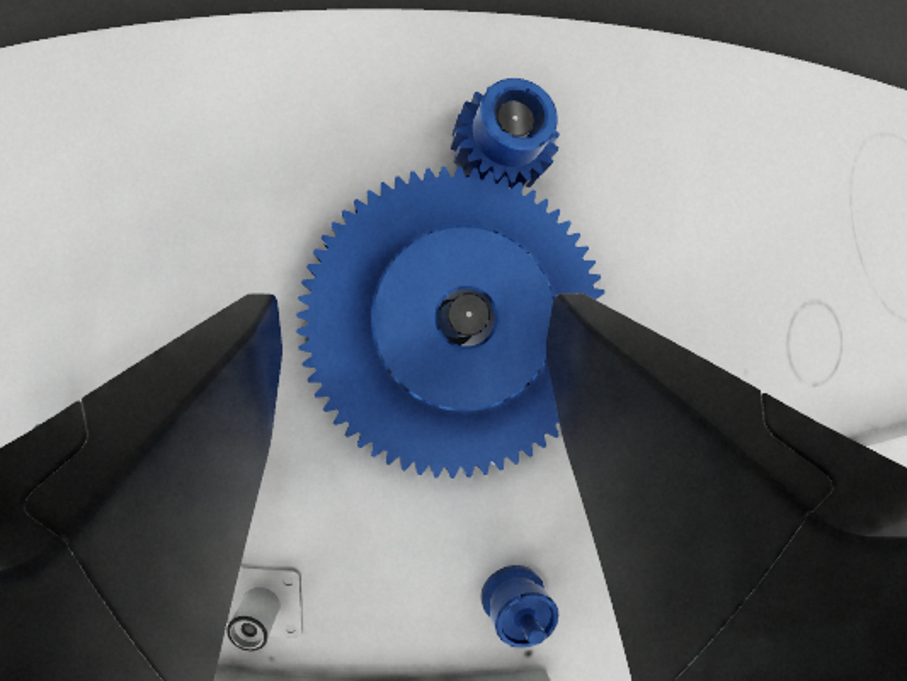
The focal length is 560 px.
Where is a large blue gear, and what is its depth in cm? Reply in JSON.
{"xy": [388, 344], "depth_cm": 9.7}
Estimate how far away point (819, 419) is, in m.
0.115
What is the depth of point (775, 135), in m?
0.125
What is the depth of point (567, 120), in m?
0.124
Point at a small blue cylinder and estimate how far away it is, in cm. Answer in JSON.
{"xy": [513, 593], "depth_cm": 9.7}
